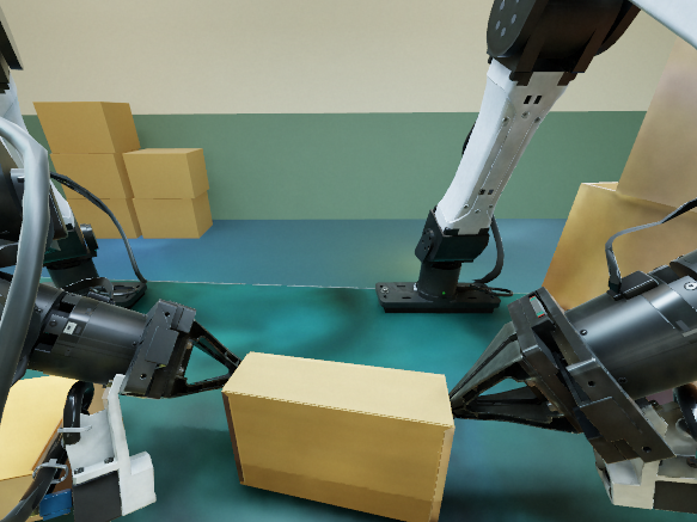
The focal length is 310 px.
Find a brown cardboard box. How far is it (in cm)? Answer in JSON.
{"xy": [387, 434], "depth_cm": 21.6}
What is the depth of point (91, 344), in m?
0.208
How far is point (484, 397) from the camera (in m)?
0.235
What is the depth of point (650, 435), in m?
0.149
